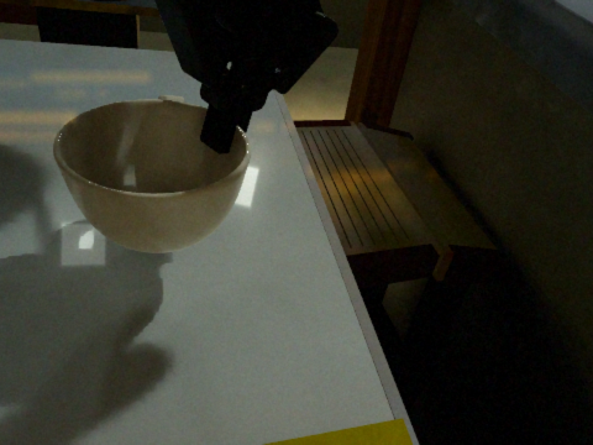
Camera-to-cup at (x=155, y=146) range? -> 14.2 inches.
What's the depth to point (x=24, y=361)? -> 12.1 inches.
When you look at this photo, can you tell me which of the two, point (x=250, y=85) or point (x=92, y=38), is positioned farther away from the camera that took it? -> Point (x=92, y=38).
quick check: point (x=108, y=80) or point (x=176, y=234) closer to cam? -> Point (x=176, y=234).
